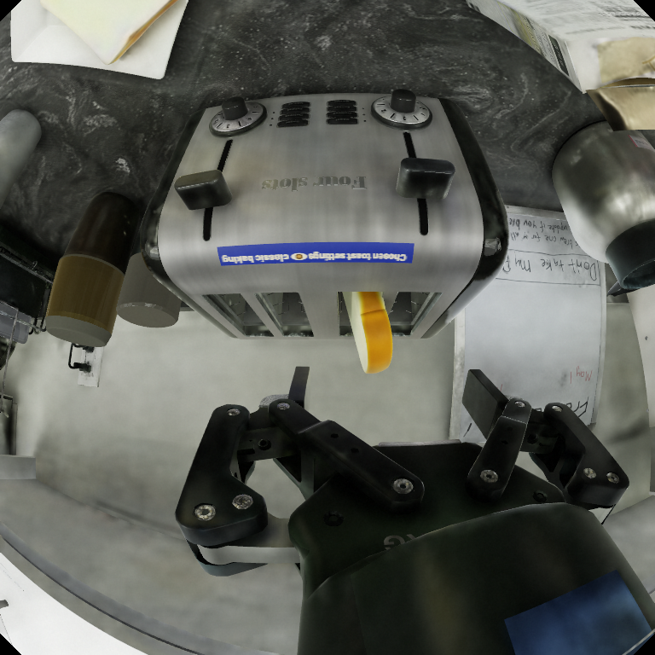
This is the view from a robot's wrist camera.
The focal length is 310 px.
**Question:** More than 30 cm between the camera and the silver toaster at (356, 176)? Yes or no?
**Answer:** no

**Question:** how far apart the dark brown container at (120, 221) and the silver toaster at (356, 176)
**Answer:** approximately 34.7 cm

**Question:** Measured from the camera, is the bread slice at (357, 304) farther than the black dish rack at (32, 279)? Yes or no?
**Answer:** no

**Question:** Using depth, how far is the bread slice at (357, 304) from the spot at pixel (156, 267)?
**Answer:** approximately 15.9 cm

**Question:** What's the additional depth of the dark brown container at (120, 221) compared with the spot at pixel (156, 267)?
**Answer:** approximately 14.1 cm

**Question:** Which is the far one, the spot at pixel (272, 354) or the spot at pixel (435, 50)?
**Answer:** the spot at pixel (272, 354)

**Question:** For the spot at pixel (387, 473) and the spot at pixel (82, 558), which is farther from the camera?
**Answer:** the spot at pixel (82, 558)

